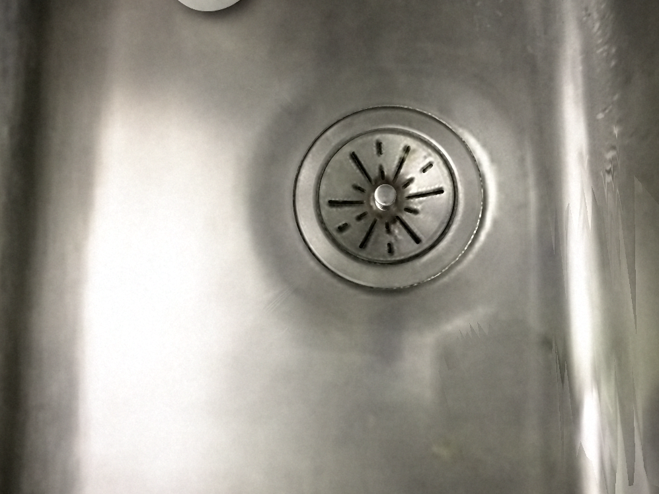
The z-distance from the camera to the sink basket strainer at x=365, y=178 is 25.6 centimetres.
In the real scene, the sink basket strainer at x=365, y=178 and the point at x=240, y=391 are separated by 15.4 centimetres, point to point.
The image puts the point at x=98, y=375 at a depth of 24.4 centimetres.
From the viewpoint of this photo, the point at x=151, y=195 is 25.3 centimetres away.
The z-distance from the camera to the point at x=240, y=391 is 23.3 centimetres.
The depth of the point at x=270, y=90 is 25.1 centimetres.
